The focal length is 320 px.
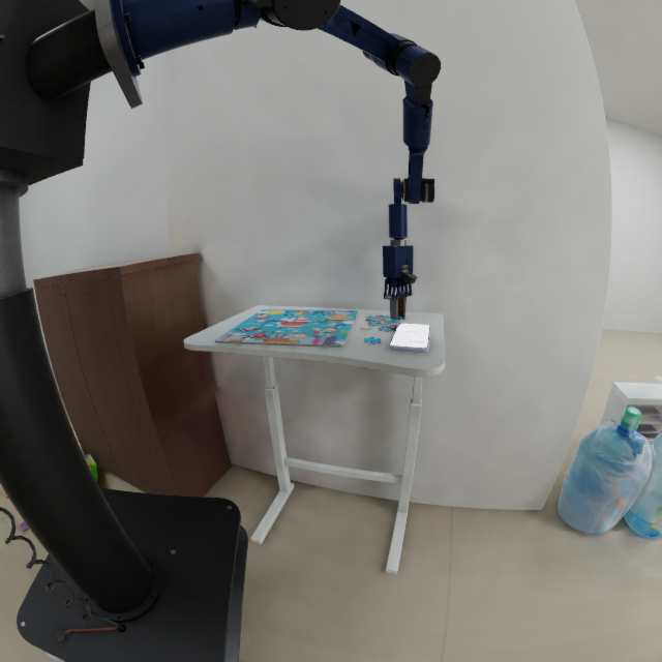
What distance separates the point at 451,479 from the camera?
3.444ft

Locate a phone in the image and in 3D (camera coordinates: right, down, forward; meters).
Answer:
(404,340), at (0.153, 0.020, 0.658)

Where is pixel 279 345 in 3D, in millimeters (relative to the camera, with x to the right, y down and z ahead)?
(-109, 32, 684)

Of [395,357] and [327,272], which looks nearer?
[395,357]

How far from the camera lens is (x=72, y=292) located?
911mm

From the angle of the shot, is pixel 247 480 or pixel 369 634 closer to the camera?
pixel 369 634

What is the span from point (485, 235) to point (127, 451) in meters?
1.494

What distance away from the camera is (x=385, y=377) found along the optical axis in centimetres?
101.6

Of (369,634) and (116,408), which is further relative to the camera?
(116,408)

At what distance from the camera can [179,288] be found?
1.032 metres

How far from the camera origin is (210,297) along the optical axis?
114.7 cm

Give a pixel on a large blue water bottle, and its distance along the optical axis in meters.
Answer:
(623, 474), 0.671 meters

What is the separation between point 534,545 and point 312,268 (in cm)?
125.3

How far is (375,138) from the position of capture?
31.76 inches

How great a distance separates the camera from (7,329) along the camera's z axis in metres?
0.241

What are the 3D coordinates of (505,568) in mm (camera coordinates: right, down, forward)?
(581, 791, 762)

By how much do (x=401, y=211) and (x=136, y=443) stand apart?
1203 millimetres

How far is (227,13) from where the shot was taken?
0.714 ft

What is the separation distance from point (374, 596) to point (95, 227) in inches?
77.10

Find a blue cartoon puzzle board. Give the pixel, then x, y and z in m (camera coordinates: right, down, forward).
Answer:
(256, 331), at (-0.183, 0.001, 0.774)
